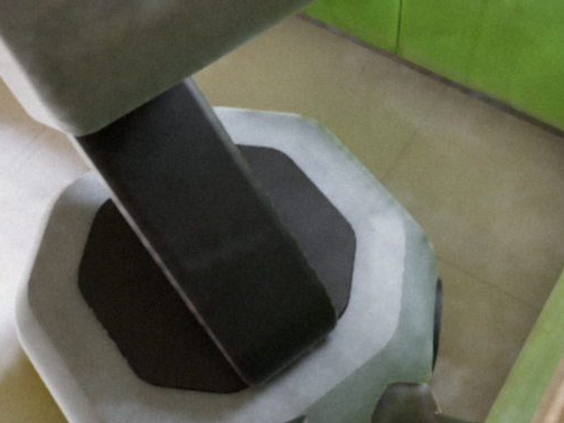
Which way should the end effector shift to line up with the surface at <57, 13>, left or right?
Left
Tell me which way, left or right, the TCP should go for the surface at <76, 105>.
Left
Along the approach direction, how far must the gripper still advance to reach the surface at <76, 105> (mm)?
92 mm
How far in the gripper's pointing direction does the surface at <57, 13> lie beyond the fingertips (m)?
0.064 m
